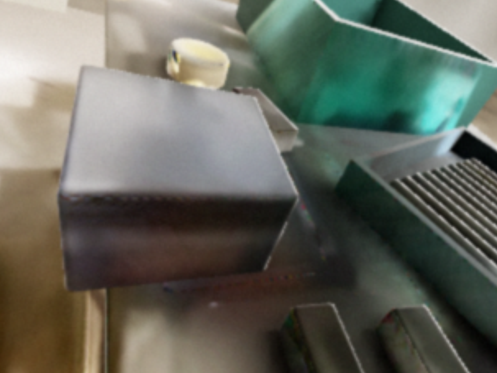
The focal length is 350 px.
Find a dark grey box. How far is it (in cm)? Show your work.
Position in the image: (128, 176)
Edges: (60, 175), (290, 216)
Apparent size = √((290 - 60)² + (216 - 175)²) = 234 px
Actual size ≈ 11.2 cm
Distance from the camera = focal length · actual size / apparent size = 350 · 11.2 / 234 = 16.8 cm
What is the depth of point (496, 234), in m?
0.346
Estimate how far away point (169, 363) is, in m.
0.175
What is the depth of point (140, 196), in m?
0.158
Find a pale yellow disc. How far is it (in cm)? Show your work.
Position in the image: (209, 74)
Edges: (167, 57), (227, 69)
Apparent size = √((227 - 167)² + (69 - 57)²) = 61 px
Actual size ≈ 6.5 cm
Distance from the camera = focal length · actual size / apparent size = 350 · 6.5 / 61 = 37.3 cm
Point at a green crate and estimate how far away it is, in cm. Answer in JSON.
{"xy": [348, 28], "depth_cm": 35.5}
